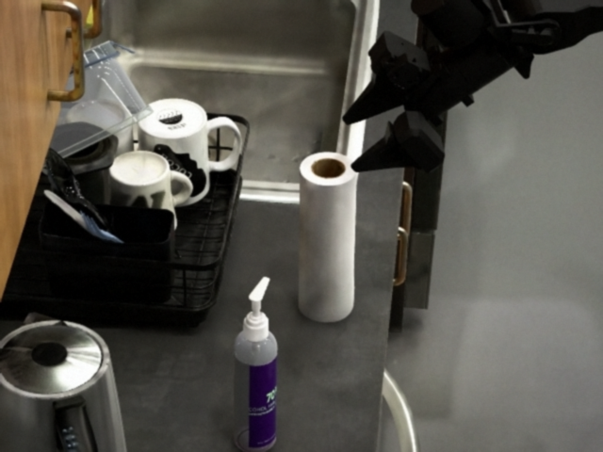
I'd like the distance from the camera to the spot at column 77, row 234.
Answer: Judging by eye, the spot at column 77, row 234 is 255 centimeters from the camera.
Distance from the black dish rack at column 25, row 253 to the white paper towel roll at column 325, row 189?
Answer: The real-world distance between the white paper towel roll at column 325, row 189 and the black dish rack at column 25, row 253 is approximately 35 centimeters.
Measure the straight-line distance from the serving spoon at column 71, row 188 to the spot at column 532, row 219.
Answer: The spot at column 532, row 219 lies at a distance from the serving spoon at column 71, row 188 of about 181 centimeters.
what depth is the white paper towel roll at column 325, row 189 at
Answer: The white paper towel roll at column 325, row 189 is at a depth of 248 centimeters.
Need depth of the container lid at column 105, row 49 from the camera.
Answer: Judging by eye, the container lid at column 105, row 49 is 258 centimeters from the camera.
